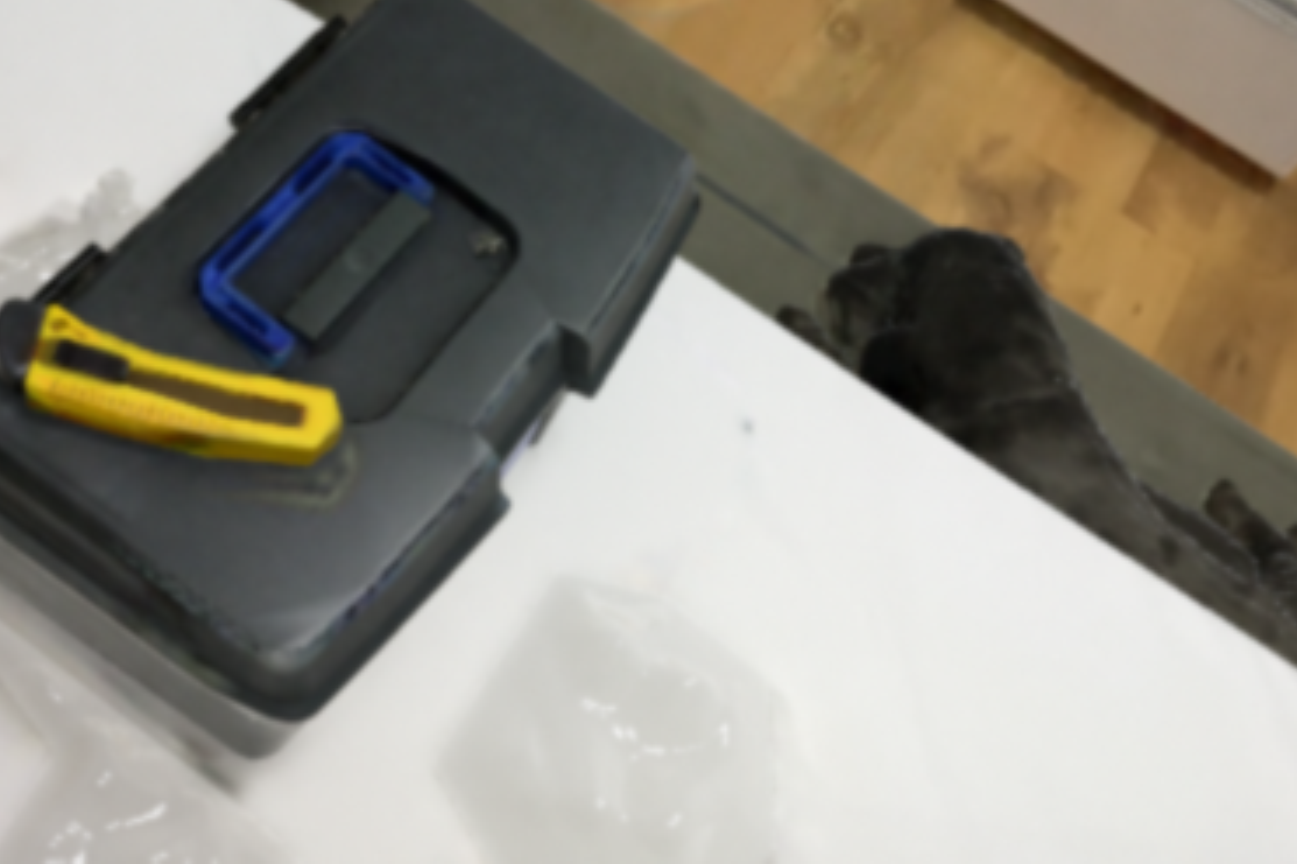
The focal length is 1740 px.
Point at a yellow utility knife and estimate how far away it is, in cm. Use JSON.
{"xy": [190, 407], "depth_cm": 71.4}
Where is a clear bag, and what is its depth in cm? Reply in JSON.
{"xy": [571, 774], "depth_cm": 80.2}
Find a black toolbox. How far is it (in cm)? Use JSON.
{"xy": [319, 547], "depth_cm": 72.0}
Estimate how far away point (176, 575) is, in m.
0.698
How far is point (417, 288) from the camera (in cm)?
81.2
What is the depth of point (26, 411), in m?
0.716
